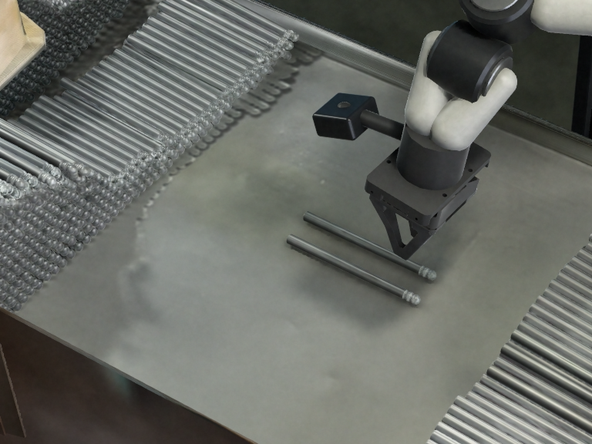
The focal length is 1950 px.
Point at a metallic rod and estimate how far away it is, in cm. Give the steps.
Pixel: (350, 267)
Edge pixels: (286, 237), (420, 301)
Apparent size = √((420 − 286)² + (301 − 237)²) = 148 px
Actual size ≈ 14.3 cm
Distance = focal length × actual size ÷ apparent size = 1950 × 14.3 ÷ 148 = 188.4 cm
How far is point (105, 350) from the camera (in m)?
1.733
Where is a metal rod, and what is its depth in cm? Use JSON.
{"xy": [451, 434], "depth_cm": 152.2}
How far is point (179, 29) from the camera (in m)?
1.976
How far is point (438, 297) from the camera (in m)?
1.768
